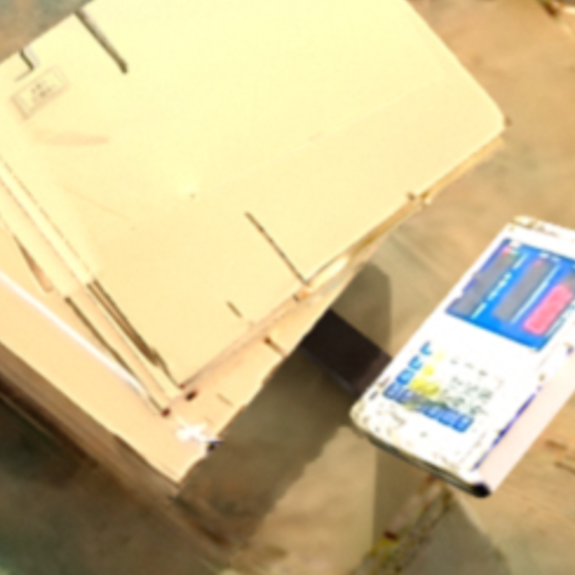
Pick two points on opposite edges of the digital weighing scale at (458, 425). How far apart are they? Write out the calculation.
True size ≈ 24.1 cm
Opposite edges: (373, 445), (551, 225)
Size in the image = √((551 - 373)² + (445 - 225)²) = 283 px
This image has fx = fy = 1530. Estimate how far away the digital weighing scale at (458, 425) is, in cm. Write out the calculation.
Distance = focal length · true size / size in the image = 1530 · 24.1 / 283 = 130.3 cm
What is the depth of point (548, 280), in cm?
125.3
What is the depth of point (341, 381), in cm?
156.3
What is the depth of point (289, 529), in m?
1.556
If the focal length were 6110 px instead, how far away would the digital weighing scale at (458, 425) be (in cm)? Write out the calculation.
Distance = focal length · true size / size in the image = 6110 · 24.1 / 283 = 520.3 cm
